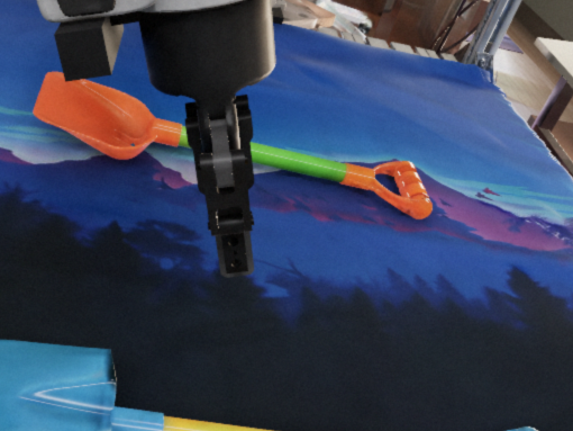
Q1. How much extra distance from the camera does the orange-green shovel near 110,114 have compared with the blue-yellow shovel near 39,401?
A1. approximately 32 cm

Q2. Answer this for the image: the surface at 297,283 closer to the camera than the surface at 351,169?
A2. yep

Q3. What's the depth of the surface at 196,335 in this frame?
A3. approximately 51 cm

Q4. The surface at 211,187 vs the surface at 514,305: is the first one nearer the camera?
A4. yep

